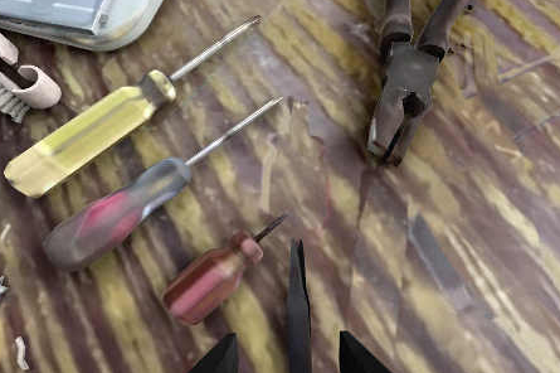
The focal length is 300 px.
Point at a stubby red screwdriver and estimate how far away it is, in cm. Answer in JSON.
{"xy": [214, 280], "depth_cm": 13.4}
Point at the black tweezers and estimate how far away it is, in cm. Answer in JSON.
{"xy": [298, 329], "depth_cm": 14.1}
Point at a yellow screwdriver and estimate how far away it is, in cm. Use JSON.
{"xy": [33, 179], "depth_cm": 15.4}
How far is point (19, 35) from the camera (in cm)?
20.2
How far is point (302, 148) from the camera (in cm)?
17.4
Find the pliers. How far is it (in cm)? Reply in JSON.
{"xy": [410, 74], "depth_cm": 17.0}
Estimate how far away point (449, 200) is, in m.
0.162
